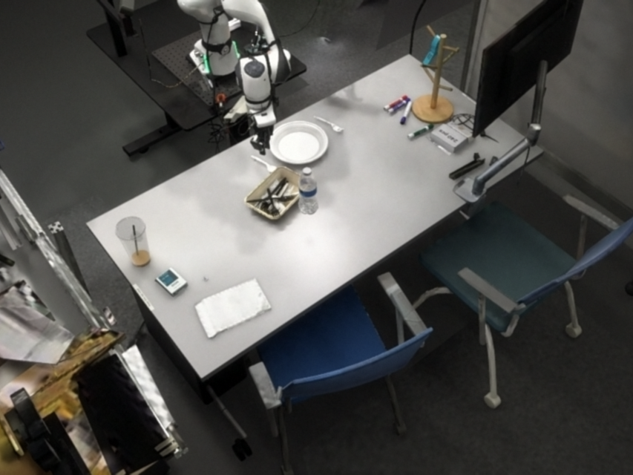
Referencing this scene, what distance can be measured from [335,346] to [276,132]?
847mm

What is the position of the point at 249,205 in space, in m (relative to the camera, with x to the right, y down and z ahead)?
(-0.231, -0.109, 2.431)

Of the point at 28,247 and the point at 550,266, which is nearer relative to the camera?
the point at 28,247

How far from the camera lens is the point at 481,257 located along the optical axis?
2.686m

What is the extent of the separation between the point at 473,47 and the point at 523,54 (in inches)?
46.50

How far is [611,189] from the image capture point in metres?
3.222

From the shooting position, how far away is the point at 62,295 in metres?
2.266

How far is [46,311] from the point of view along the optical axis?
2125 mm

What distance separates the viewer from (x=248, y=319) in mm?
2197

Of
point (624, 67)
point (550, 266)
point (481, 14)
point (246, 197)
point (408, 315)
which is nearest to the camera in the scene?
point (408, 315)

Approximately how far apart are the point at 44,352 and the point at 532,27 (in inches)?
73.33

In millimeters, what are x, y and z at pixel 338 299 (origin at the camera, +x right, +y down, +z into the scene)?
(80, 229, 2580)

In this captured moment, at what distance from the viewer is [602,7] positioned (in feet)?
9.108

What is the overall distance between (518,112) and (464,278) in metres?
1.411

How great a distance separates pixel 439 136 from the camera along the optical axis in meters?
2.652

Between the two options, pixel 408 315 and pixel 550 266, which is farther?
pixel 550 266

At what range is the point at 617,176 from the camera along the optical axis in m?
3.153

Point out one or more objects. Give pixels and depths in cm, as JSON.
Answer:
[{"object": "office chair", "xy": [502, 266], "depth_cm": 266.0}, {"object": "clear water bottle", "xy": [310, 192], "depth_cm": 236.7}, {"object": "white rectangular sheet", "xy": [246, 307], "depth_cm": 222.1}, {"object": "wooden mug tree", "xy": [428, 110], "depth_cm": 277.0}, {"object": "plastic cup", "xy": [140, 254], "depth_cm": 227.6}]
